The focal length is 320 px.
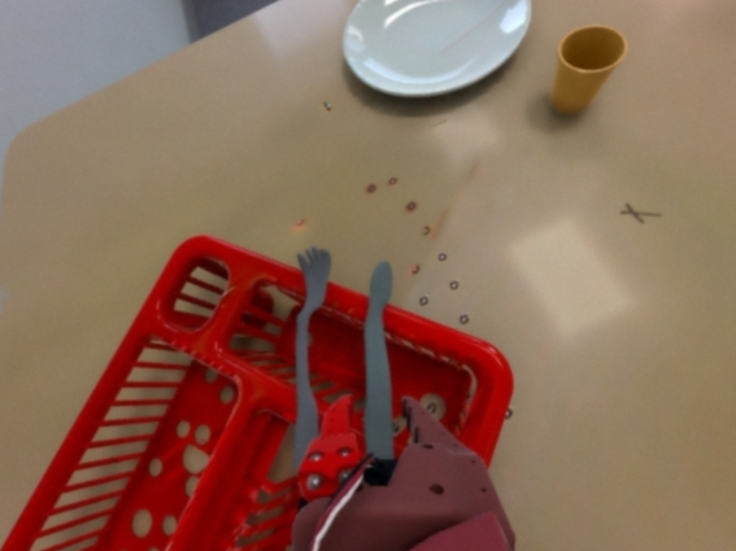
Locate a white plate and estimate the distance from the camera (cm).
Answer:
[419, 13], 37.5 cm

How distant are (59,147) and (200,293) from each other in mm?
349

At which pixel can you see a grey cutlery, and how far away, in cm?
(304, 423), 19.5 cm

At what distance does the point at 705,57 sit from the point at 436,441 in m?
0.41

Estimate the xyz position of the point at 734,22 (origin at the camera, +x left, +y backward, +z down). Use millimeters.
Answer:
(-337, -281, -231)

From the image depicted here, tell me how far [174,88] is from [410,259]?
1.347 ft

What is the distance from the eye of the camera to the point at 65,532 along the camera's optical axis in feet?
0.94

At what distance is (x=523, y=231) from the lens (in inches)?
10.59

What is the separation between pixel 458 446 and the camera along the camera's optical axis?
0.13 meters

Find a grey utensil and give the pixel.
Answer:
(382, 433)

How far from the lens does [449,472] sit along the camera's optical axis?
0.10 metres

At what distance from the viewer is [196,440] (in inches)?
11.16

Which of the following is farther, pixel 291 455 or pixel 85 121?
pixel 85 121

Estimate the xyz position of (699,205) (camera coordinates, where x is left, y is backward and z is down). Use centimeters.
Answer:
(-26.3, -24.1, -5.5)

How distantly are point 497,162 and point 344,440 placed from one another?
276 millimetres

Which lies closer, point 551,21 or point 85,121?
point 551,21

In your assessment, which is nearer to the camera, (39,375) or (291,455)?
(291,455)

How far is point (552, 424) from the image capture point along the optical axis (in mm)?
220

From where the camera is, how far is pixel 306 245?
1.043 ft

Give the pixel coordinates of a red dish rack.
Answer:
[235,471]

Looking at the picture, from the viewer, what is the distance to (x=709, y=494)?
0.615 ft
